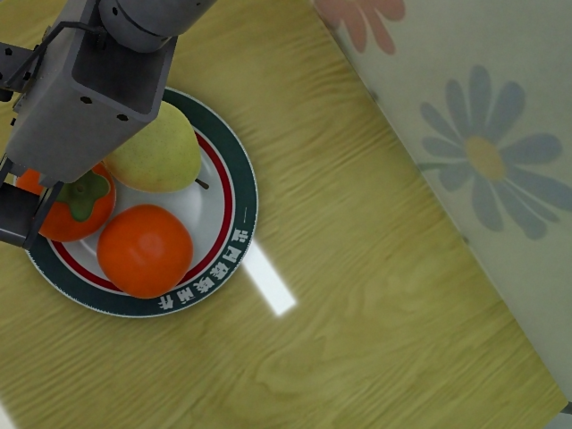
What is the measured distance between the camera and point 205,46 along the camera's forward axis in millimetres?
587

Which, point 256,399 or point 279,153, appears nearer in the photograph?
point 256,399

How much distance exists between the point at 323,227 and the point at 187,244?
0.147 m

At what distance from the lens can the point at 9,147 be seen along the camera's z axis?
0.324 m

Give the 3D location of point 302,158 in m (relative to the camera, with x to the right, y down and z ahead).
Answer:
(0.016, -0.053, 0.594)

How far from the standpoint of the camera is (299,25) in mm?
620

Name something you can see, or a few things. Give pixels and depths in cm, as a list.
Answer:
- orange persimmon [156,247]: 47.7 cm

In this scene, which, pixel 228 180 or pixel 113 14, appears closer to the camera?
pixel 113 14

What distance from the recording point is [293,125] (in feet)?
1.962

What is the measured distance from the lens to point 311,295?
57.1 centimetres

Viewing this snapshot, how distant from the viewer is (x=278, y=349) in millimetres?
553

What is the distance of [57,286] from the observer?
486mm

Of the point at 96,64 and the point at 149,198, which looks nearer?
the point at 96,64

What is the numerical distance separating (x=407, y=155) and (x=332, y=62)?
118mm

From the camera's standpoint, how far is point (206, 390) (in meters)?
0.529

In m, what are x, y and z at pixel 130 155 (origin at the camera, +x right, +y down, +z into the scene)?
(-0.117, -0.044, 0.475)

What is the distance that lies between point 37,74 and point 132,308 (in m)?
0.234

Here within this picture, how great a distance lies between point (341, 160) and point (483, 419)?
28.0 cm
